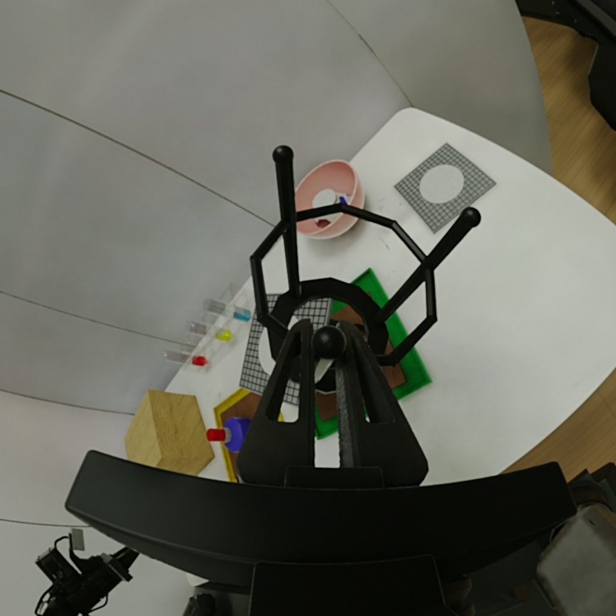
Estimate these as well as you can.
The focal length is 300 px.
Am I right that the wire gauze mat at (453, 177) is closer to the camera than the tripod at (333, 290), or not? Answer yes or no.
no
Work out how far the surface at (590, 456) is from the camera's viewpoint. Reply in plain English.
Roughly 0.560 m from the viewpoint.
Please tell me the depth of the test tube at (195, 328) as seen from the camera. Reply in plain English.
The test tube at (195, 328) sits about 0.570 m away.
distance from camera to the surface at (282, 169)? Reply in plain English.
Around 0.137 m.
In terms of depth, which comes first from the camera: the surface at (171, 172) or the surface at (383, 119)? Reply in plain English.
The surface at (171, 172) is closer to the camera.
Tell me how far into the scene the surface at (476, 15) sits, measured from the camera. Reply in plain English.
Looks like 0.341 m.
